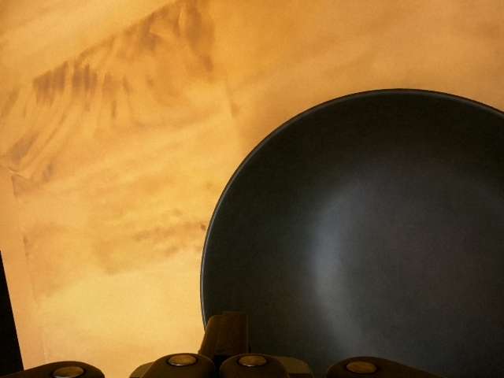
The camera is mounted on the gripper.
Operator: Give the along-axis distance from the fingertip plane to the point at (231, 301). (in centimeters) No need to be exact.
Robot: 12 centimeters
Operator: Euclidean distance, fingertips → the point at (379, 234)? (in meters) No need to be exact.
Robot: 0.15 meters
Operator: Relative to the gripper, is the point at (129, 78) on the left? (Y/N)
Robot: Y
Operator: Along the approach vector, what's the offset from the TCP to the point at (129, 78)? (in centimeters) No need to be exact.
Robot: 21 centimeters
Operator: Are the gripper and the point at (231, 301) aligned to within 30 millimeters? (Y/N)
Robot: Y
